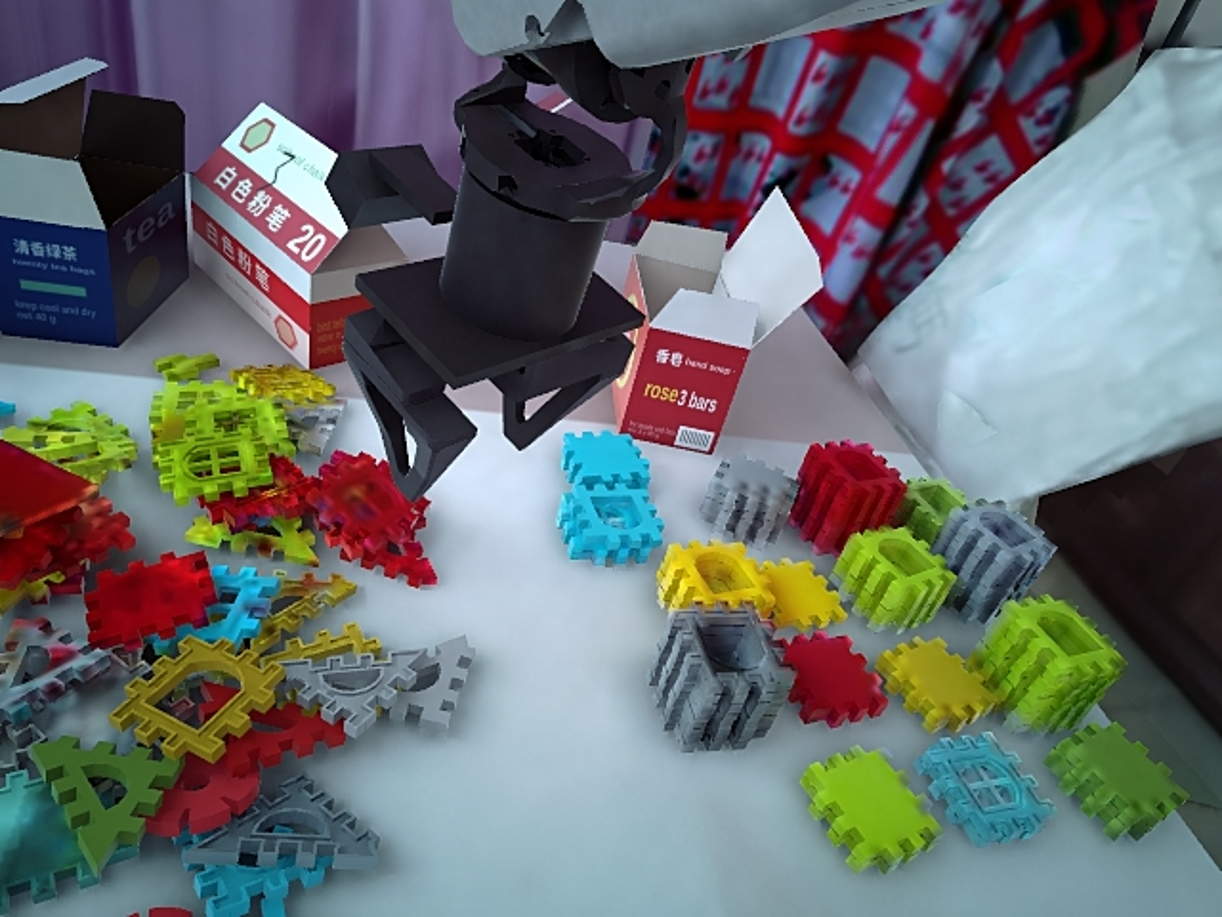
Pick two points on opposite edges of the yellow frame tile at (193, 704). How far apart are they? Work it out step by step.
True span ≈ 5.5 cm
Edge pixels: (164, 756), (230, 640)
Span in pixels = √((230 − 164)² + (756 − 640)²) = 133 px
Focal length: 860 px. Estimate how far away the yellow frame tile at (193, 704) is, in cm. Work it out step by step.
Distance from the camera = focal length × true span ÷ span in pixels = 860 × 5.5 ÷ 133 = 35.6 cm
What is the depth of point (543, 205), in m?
0.289
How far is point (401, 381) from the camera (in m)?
0.329
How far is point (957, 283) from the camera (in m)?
0.732
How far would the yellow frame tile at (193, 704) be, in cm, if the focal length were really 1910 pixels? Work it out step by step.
Distance from the camera = focal length × true span ÷ span in pixels = 1910 × 5.5 ÷ 133 = 79.0 cm
